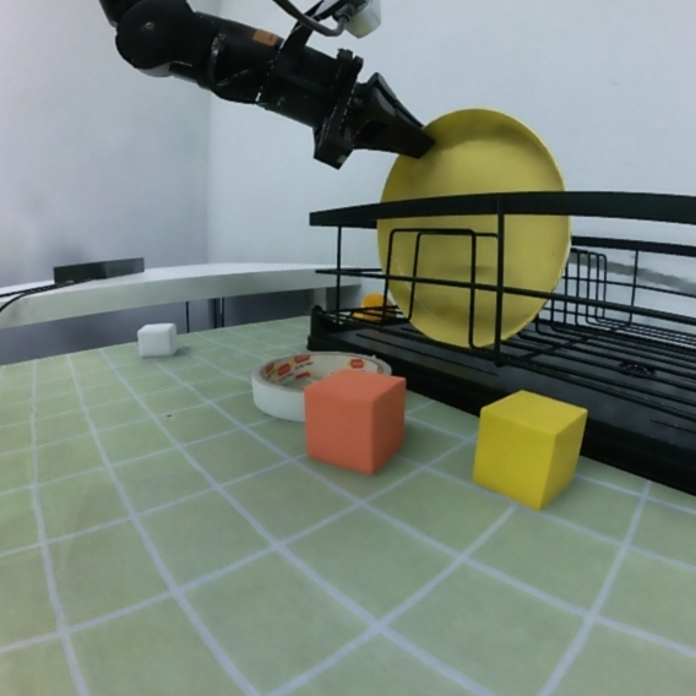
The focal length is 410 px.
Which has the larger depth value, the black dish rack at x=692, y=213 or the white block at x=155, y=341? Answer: the white block
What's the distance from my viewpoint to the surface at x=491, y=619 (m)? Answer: 0.091 m
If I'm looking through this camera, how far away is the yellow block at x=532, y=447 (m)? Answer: 0.137 m
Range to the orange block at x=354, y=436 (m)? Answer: 0.171 m
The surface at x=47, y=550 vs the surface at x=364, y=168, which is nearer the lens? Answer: the surface at x=47, y=550
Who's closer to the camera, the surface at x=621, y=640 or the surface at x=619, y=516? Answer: the surface at x=621, y=640
